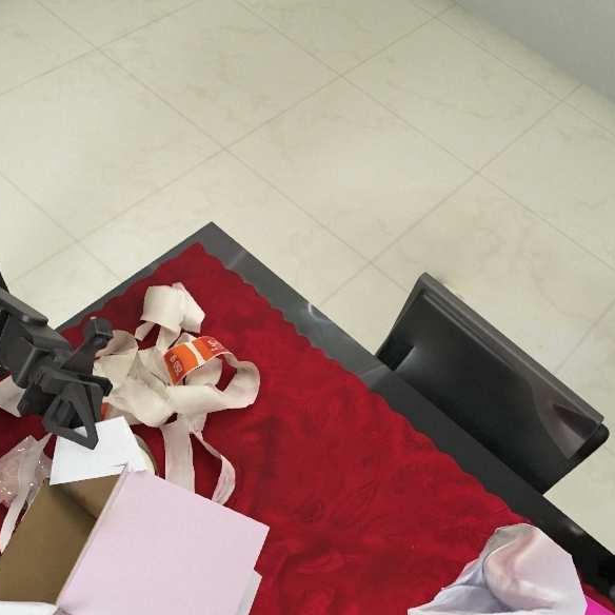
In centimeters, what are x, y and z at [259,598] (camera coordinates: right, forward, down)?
(-6.4, 113.5, 38.8)

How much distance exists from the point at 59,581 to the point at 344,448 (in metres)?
0.48

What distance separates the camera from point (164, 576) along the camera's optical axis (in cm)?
85.2

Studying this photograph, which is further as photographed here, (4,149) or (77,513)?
(4,149)

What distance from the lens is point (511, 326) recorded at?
2.54 meters

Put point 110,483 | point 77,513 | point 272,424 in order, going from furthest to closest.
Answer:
point 272,424 → point 77,513 → point 110,483

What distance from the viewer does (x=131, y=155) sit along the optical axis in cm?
262.3

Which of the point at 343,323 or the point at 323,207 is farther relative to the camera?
the point at 323,207

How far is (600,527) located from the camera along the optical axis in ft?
7.24

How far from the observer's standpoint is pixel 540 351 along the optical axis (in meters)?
2.51

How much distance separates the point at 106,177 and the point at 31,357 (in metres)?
1.61

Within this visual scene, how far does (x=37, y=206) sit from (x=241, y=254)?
3.830 feet

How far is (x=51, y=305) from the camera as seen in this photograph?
7.348 ft

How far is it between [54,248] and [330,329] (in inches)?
47.35

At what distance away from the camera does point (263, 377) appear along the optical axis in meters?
1.34

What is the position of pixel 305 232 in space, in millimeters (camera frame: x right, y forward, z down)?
(-5, 2588, -229)

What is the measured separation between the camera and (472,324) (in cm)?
135.7
